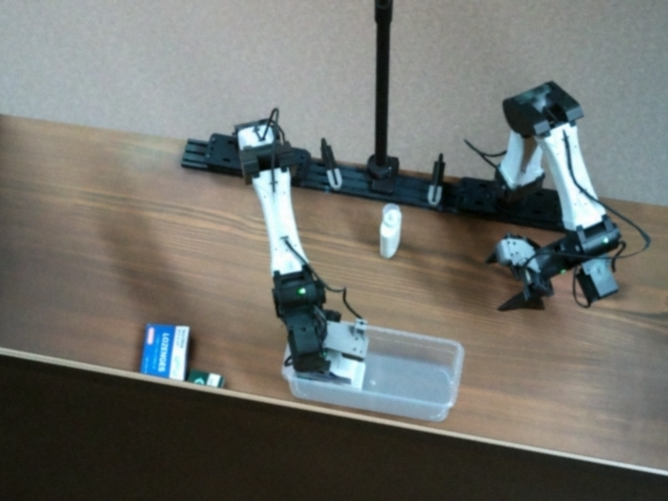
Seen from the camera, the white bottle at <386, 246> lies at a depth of 3.08 meters.
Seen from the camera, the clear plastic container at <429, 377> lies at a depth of 3.01 meters.
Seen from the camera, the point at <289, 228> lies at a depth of 2.73 meters.
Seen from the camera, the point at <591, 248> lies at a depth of 2.76 meters.
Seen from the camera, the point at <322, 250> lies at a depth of 3.14 meters.
